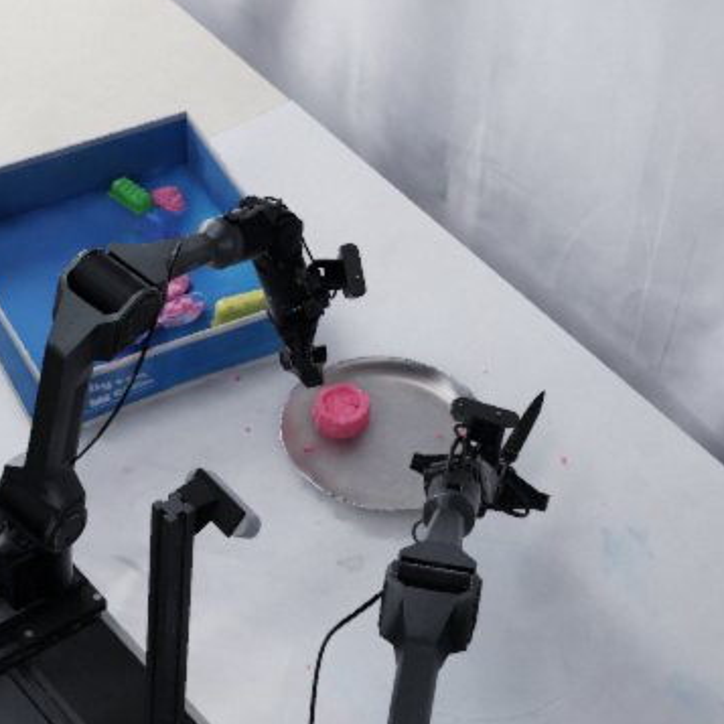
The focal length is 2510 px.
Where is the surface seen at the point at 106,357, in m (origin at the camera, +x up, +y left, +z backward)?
(0.004, 0.268, -2.620)

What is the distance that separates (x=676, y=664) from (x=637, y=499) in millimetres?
251

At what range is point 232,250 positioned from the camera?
2.73m

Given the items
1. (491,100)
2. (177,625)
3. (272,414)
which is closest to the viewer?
(177,625)

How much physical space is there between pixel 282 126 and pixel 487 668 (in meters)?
0.97

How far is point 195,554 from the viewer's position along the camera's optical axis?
2949 mm

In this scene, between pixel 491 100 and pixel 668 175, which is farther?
pixel 491 100

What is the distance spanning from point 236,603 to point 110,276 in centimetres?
48.2

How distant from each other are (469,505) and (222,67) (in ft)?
3.71

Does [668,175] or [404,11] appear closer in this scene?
[668,175]

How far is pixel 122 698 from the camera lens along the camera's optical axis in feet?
12.21

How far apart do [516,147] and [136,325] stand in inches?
34.32

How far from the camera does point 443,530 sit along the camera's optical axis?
2619 mm

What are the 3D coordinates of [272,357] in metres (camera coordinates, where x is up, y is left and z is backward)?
(0.005, 0.113, -3.181)

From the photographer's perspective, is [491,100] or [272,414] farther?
[491,100]

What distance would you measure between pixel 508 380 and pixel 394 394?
0.15 metres

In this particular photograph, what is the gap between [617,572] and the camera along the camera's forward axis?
9.793 ft

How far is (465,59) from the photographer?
3353 mm

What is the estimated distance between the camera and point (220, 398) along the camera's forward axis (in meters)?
3.13

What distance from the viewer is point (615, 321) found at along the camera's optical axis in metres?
3.30

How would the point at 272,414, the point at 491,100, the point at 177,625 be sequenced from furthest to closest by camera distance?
1. the point at 491,100
2. the point at 272,414
3. the point at 177,625

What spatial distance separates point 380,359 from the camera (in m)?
3.18

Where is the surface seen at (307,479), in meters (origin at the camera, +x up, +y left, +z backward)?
(-0.142, 0.066, -3.023)
